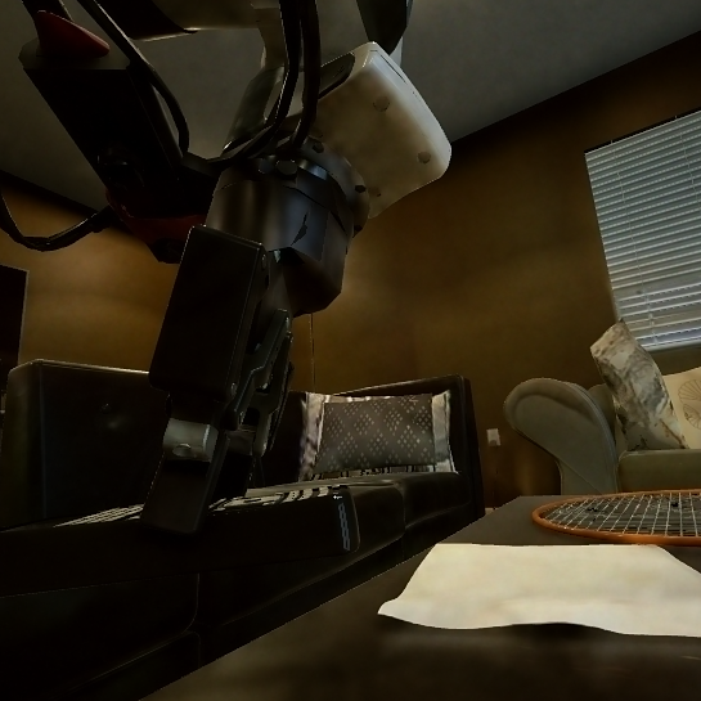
For this image, determine the depth of the spot at pixel (391, 638).

Approximately 18.7cm.

Need the closer of the black remote at (35, 552) and the white napkin at (449, 597) to the camera.

The black remote.

Does the spot at pixel (368, 688) lie beyond 7cm of the camera? Reply YES or NO.

YES.

Checking: how far is the spot at pixel (156, 185) from my camera right now?

Approximately 23.9cm.

What distance is the spot at pixel (665, 380) from the camera at?

Approximately 154.6cm.

How far apart, point to point, are the white napkin at (449, 597) and the black remote at (35, 552)?

Approximately 19.0cm.

distance from camera to the spot at pixel (140, 627)?

Approximately 48.5cm.

